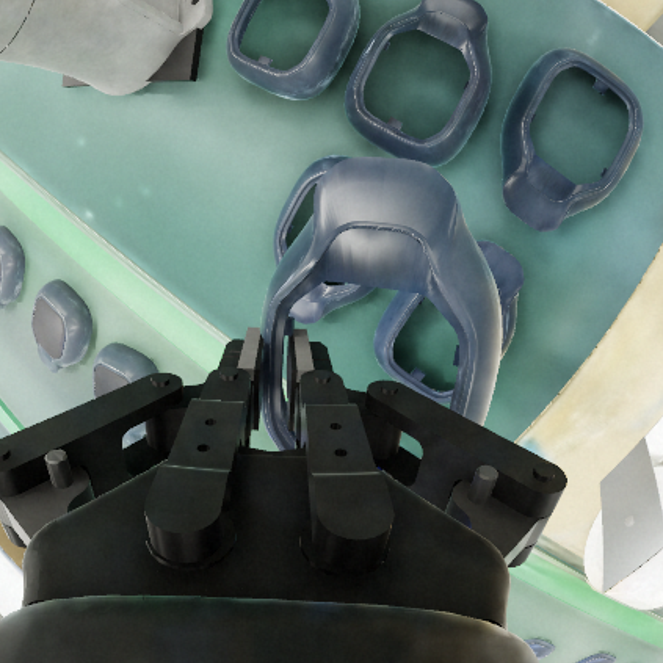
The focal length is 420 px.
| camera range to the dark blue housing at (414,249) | 121 mm |
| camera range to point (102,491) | 88 mm |
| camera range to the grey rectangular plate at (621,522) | 244 mm |
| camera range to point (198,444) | 77 mm |
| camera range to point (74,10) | 180 mm |
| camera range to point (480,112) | 233 mm |
